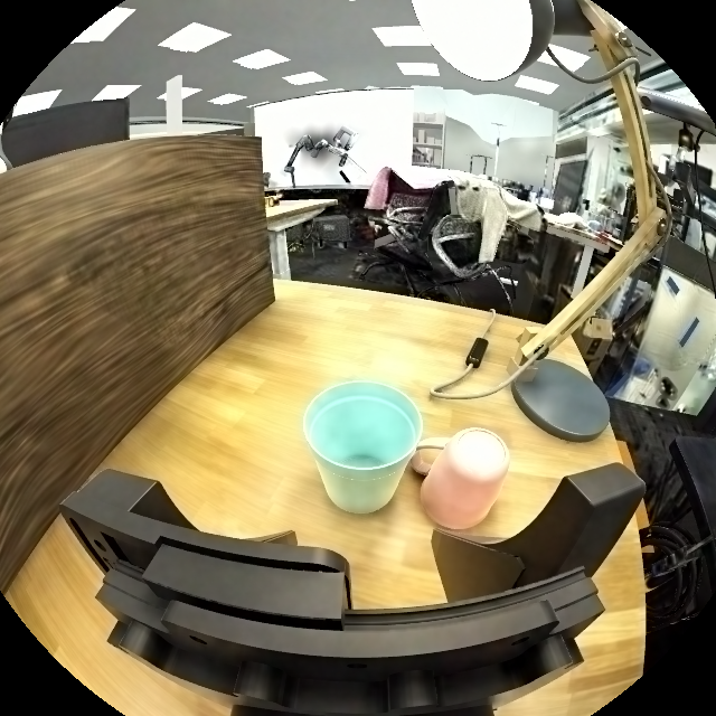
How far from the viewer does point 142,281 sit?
0.799 ft

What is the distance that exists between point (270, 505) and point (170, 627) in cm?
21.3

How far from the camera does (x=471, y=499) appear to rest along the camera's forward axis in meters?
0.171

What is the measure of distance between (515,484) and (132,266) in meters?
0.422

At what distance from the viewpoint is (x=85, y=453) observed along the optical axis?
0.194 metres

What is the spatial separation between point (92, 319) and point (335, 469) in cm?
25.7

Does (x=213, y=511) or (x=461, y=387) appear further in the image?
(x=461, y=387)

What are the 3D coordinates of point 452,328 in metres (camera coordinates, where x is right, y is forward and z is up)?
(0.148, 0.443, 0.046)

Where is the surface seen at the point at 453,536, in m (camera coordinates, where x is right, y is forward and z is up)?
(0.041, 0.105, -0.076)

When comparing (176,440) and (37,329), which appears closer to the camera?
(37,329)

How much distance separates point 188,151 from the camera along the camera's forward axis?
9.46 inches

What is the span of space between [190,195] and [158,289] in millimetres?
118

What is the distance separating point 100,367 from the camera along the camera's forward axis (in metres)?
0.210

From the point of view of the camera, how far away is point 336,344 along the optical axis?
0.401 m

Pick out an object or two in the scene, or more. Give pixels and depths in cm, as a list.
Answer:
- pink cup [454, 487]: 17.4 cm
- mint green cup [371, 449]: 24.1 cm
- desk lamp [458, 39]: 14.2 cm

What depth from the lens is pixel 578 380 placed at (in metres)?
0.316

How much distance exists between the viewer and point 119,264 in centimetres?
21.0

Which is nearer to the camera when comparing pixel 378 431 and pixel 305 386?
pixel 378 431
